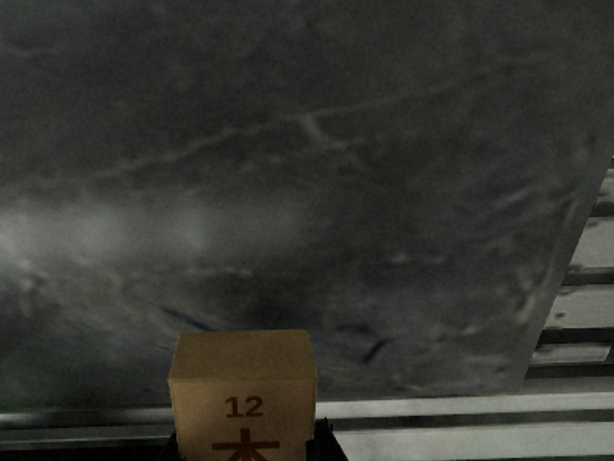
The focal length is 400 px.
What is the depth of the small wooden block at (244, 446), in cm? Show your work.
Actual size ≈ 2.6 cm
Opposite edges: (178, 448), (304, 445)
Apparent size = √((304 − 178)² + (448 − 445)²) = 126 px
Distance = focal length × actual size / apparent size = 400 × 2.6 / 126 = 8.3 cm
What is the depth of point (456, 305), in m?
0.15
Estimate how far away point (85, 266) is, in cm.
14.4
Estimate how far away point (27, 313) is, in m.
0.15
